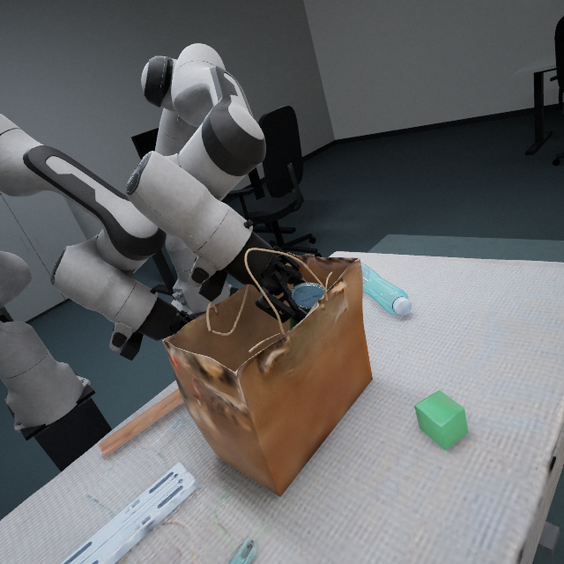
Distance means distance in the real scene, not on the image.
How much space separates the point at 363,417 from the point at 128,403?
1845mm

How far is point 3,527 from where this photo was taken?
722mm

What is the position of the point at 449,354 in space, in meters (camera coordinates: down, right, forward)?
(0.138, 0.319, 0.775)

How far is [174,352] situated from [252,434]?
0.162 meters

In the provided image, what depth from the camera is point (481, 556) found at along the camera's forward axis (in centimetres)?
47.2

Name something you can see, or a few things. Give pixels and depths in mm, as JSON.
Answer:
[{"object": "brown paper bag", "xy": [307, 382], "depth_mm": 606}, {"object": "green block", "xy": [443, 426], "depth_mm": 586}, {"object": "light-blue water bottle", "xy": [386, 294], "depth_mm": 922}, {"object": "white folded laptop stand", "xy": [121, 540], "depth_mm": 611}, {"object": "brown wooden stick", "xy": [149, 414], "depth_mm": 838}, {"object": "teal hand brush", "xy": [241, 551], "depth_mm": 551}]

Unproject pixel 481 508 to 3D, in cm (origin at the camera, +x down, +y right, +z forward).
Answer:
(28.8, 25.4, 51.7)

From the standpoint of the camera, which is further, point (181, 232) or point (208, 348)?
point (208, 348)

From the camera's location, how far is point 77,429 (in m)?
0.994

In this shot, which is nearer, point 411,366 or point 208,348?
point 208,348

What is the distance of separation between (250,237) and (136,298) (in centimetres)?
27.0

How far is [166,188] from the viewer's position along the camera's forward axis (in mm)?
538

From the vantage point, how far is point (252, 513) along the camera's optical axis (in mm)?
605

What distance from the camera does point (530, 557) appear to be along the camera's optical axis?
0.510 m

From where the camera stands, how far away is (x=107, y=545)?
24.06 inches

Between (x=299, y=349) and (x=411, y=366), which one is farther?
(x=411, y=366)

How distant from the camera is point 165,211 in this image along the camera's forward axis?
0.546 metres

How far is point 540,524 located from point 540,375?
231mm
